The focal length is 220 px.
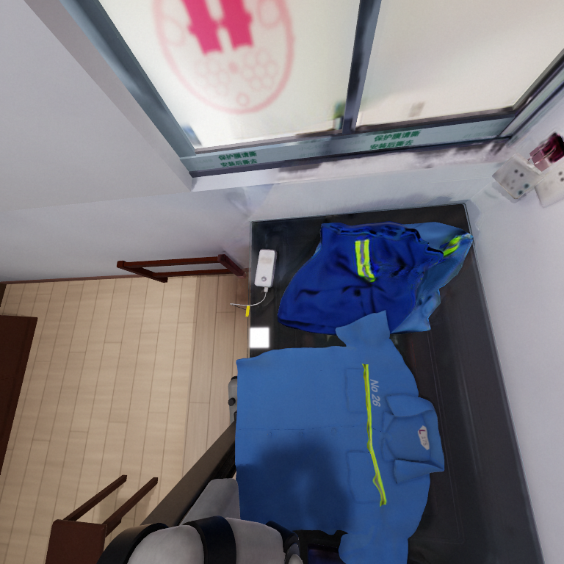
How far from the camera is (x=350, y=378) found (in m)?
0.78

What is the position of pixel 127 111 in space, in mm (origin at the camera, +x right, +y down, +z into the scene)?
(-359, -397, 516)

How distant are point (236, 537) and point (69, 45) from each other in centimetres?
87.0

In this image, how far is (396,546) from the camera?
2.160 feet

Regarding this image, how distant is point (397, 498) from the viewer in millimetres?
690

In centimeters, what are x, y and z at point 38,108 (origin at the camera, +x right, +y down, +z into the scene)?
(-53.4, -38.1, 48.7)

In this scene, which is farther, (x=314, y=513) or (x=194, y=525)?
(x=314, y=513)

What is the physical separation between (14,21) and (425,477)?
4.557 feet

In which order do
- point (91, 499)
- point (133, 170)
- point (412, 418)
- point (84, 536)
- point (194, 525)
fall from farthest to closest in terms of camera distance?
point (91, 499) > point (84, 536) > point (412, 418) > point (133, 170) > point (194, 525)

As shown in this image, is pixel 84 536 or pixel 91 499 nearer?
pixel 84 536

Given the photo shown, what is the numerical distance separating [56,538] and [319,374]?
1.63m

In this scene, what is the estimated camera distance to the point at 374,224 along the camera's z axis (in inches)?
34.46

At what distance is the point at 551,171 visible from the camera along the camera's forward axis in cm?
55.2

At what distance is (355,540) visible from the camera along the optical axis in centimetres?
68.3

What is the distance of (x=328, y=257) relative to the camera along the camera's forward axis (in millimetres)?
864

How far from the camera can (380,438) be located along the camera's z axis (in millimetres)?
731

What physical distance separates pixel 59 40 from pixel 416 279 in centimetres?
96.9

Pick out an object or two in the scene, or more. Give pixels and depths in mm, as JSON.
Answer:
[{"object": "white wall socket", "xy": [510, 177], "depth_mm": 622}, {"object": "white power bank", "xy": [264, 257], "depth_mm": 907}, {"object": "light blue work shirt", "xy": [295, 449], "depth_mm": 760}]
